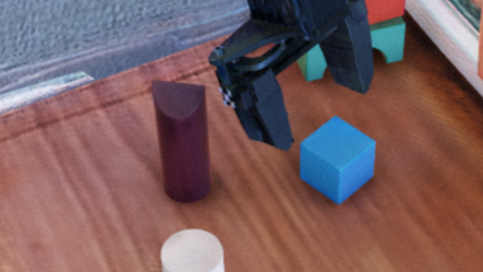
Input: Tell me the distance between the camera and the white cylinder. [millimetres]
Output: 577
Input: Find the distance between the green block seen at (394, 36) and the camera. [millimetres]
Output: 731
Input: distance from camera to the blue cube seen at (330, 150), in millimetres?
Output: 663
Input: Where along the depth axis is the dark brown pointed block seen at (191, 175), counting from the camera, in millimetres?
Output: 663
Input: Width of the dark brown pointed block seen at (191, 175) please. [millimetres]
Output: 27
